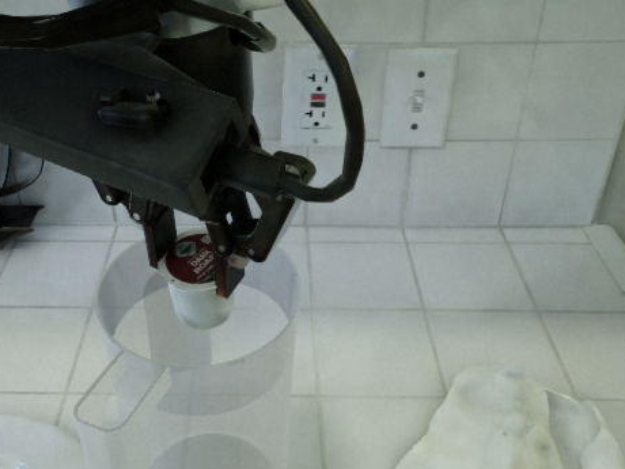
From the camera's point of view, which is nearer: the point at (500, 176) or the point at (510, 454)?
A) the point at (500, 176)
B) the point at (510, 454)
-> B)
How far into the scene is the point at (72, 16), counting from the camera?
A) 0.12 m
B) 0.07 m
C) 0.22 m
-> C)
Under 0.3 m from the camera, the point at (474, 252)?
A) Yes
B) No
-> B)
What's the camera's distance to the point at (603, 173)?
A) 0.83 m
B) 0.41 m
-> A)
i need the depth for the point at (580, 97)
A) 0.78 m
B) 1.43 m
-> A)
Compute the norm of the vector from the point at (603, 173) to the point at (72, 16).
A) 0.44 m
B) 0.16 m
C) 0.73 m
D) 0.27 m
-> C)
